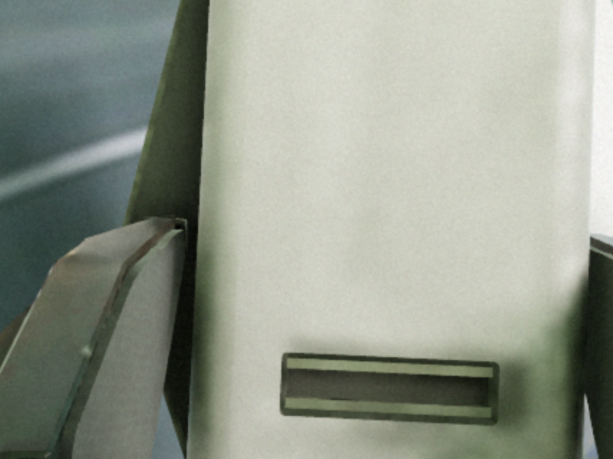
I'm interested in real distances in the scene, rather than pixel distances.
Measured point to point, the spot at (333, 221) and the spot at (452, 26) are 1.1 inches apart.
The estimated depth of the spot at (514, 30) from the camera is 3.7 inches.
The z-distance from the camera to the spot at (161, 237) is 3.9 inches.
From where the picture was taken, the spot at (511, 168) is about 3.7 inches away.
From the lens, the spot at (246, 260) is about 3.7 inches away.
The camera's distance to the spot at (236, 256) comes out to 3.7 inches.
